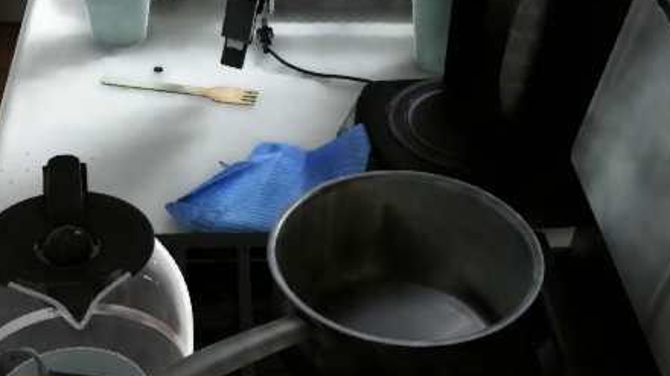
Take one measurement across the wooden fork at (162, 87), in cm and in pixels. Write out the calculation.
Real size: about 15.2 cm
Edges: (100, 81), (251, 97)
Size in pixels = sqrt((251 - 100)^2 + (97 - 81)^2) = 152 px
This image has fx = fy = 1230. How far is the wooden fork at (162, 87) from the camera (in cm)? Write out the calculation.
Depth = focal length * real size / size in pixels = 1230 * 15.2 / 152 = 123.0 cm
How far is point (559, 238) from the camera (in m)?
1.108
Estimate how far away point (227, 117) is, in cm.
121.5
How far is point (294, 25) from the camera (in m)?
1.383
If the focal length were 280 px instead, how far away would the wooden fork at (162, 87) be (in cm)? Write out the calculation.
Depth = focal length * real size / size in pixels = 280 * 15.2 / 152 = 28.0 cm
